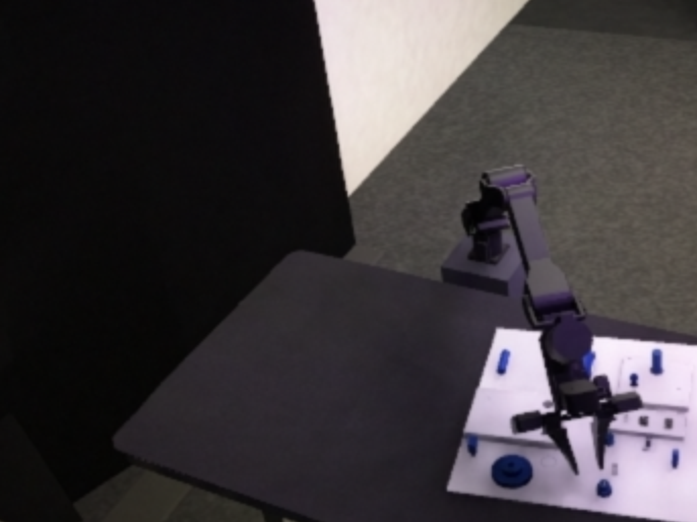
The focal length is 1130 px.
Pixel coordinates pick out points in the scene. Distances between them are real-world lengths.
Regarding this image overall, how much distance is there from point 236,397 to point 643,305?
173.0 centimetres

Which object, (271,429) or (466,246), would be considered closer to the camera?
(271,429)

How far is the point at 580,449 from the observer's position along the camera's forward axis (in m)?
1.744

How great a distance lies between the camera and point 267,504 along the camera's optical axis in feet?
5.782

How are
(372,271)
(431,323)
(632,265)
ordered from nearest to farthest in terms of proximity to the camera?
(431,323) → (372,271) → (632,265)

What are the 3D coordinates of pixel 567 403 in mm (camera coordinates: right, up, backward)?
(308, -199, -1594)

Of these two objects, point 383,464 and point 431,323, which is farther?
point 431,323

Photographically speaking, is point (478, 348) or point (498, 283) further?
point (498, 283)

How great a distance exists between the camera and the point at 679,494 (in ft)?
5.405

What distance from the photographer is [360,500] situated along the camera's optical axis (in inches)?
68.28

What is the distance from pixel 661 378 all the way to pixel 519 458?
0.284 metres

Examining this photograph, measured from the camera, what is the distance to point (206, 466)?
1841 mm

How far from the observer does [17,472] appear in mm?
2678

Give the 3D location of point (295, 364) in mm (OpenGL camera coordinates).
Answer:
(-93, -183, -2012)

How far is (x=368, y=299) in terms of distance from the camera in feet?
6.999

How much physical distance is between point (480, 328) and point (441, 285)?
14.9 centimetres

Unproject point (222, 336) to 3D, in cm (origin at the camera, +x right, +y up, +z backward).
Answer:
(-23.3, -13.9, -210.7)

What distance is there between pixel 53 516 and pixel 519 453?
4.901ft

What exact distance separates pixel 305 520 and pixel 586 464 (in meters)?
0.433

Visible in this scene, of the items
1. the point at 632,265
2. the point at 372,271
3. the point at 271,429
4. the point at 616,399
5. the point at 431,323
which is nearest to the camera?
the point at 616,399

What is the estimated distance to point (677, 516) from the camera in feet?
5.301

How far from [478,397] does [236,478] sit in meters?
0.410

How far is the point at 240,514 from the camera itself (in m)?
2.898
